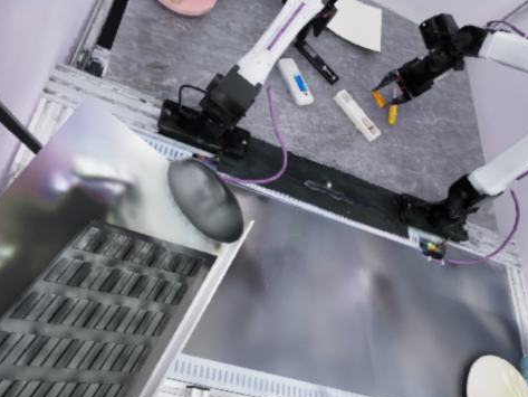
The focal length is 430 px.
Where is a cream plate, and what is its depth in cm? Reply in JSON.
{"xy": [495, 388], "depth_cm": 91.7}
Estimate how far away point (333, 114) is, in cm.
110.1
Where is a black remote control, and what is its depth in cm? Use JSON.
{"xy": [317, 63], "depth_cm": 114.0}
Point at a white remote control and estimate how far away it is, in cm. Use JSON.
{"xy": [352, 106], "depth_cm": 111.2}
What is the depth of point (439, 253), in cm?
104.6
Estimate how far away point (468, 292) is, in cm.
101.4
